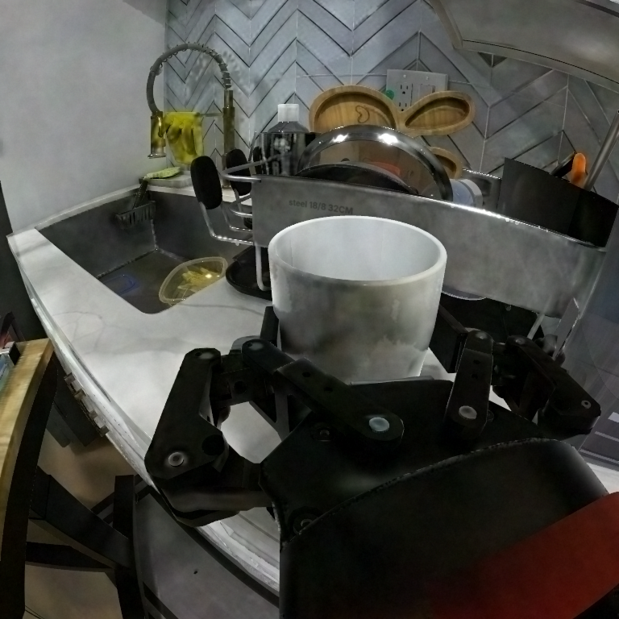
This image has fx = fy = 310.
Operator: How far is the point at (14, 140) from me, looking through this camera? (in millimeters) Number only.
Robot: 473
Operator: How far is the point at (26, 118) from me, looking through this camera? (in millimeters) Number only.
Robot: 472
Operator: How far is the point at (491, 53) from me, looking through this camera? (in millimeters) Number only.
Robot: 366
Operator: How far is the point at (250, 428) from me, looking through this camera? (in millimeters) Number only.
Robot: 190
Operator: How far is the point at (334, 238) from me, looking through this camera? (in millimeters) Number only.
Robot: 176
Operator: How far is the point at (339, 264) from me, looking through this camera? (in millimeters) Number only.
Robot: 186
